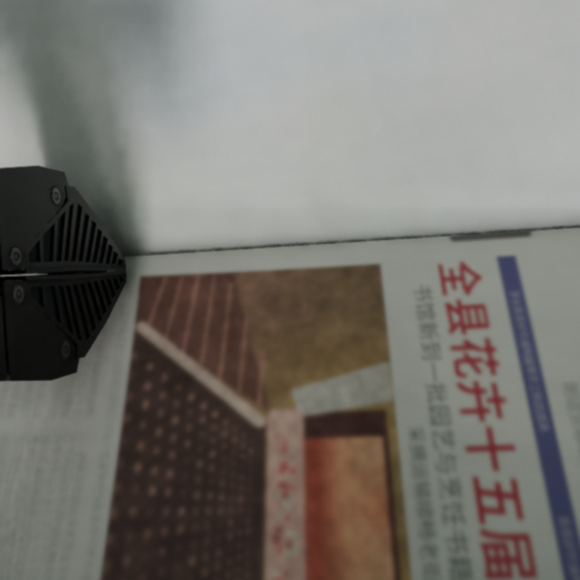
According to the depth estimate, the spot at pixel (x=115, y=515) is 166 mm from the camera.
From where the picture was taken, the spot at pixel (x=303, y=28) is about 169 mm away.
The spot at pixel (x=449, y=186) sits 192 mm from the camera.
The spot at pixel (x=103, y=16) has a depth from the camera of 169 mm.
